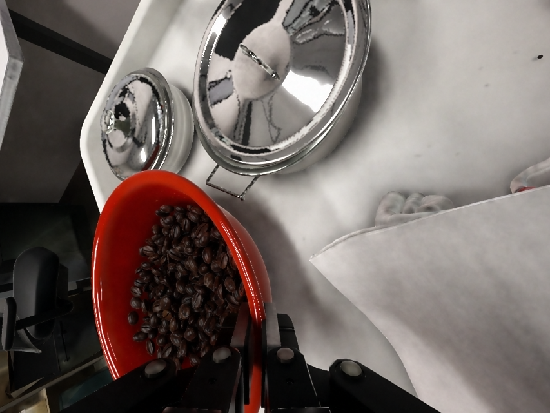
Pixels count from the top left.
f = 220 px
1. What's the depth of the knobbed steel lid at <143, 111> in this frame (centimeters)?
The depth is 16.4 cm.
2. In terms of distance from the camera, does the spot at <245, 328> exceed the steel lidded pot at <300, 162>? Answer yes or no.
no
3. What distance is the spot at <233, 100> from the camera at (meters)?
The depth is 0.119 m.
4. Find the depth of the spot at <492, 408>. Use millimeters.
I'd say 67 mm.
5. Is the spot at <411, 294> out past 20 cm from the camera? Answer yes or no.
no
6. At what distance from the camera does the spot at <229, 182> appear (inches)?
It's about 6.7 in away.
